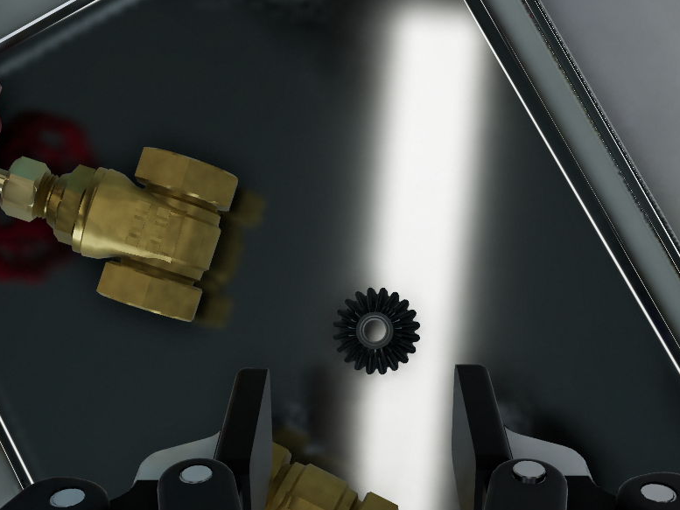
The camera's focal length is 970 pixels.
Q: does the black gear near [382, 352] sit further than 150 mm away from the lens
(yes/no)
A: yes
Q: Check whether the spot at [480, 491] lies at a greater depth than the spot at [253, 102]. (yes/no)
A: no
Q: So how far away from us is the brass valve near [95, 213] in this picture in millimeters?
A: 221
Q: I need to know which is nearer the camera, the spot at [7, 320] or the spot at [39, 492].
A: spot at [39, 492]
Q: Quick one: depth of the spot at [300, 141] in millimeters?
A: 246
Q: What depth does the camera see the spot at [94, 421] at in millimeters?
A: 244
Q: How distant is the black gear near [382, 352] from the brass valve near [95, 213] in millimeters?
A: 73
